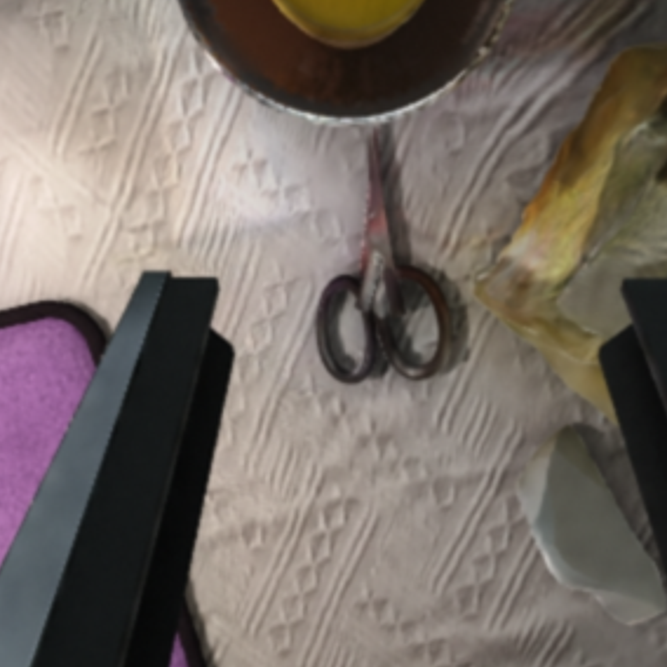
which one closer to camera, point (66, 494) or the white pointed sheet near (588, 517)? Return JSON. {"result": "point (66, 494)"}
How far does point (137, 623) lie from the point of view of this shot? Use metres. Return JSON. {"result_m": 0.088}
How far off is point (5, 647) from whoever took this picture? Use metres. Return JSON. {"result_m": 0.074}
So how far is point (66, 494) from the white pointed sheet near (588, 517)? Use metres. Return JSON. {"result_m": 0.256}
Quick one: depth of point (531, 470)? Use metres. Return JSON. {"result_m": 0.287}
